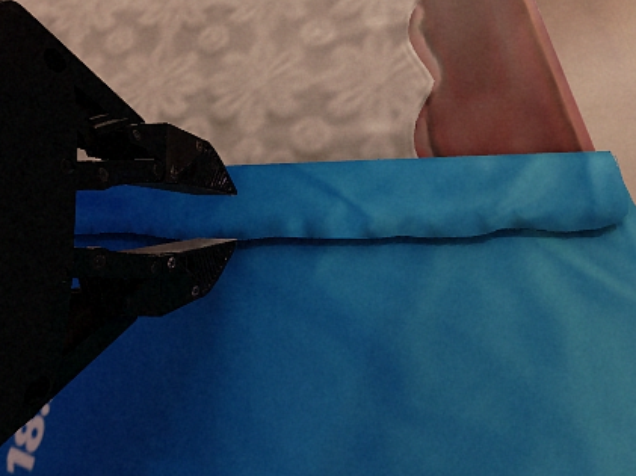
Distance from the end of the fingers to the spot at pixel <544, 212>, please. It's 20.1 cm.
Distance from the end of the fingers to the spot at pixel <259, 286>, please. It's 5.2 cm.
Distance from the end of the fingers to the spot at pixel <366, 248>, please. It's 9.7 cm.
